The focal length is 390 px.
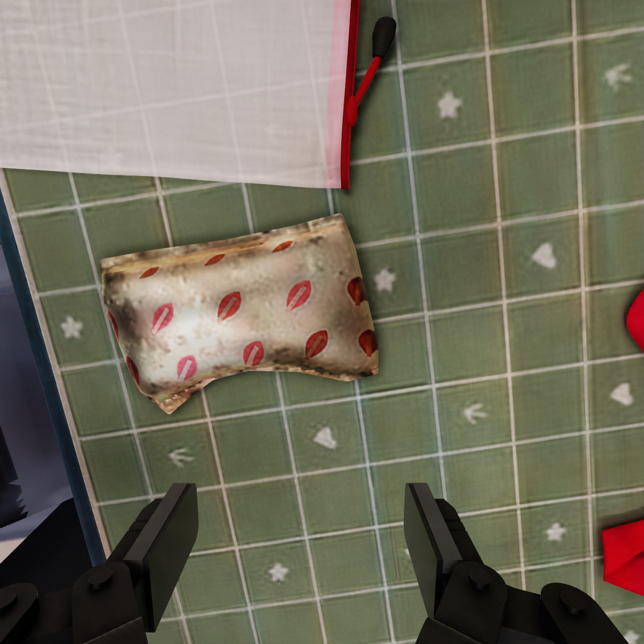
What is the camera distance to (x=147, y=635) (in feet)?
0.950

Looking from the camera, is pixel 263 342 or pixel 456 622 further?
pixel 263 342

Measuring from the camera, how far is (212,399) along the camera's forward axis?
0.258 m

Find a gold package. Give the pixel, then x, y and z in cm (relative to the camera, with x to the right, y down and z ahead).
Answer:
[313,295], at (-0.5, -1.5, 22.4)

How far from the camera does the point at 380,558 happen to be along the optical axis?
0.922 feet

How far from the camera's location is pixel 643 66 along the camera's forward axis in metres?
0.226

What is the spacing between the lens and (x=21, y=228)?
9.32 inches

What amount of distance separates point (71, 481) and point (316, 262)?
22.6 cm

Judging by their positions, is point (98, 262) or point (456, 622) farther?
point (98, 262)

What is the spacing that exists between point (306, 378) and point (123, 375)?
11.9 cm

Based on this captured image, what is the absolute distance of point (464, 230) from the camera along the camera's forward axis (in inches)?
9.49

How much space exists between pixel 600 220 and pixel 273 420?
0.243 m

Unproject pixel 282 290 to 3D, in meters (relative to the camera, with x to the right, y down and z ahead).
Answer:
(-0.023, -0.018, 0.222)

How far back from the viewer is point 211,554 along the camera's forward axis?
0.278 meters

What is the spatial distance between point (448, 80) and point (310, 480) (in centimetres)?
26.6

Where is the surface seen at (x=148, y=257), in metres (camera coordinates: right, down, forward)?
(-0.102, -0.038, 0.230)

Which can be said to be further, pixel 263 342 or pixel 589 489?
pixel 589 489

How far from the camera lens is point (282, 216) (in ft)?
0.780
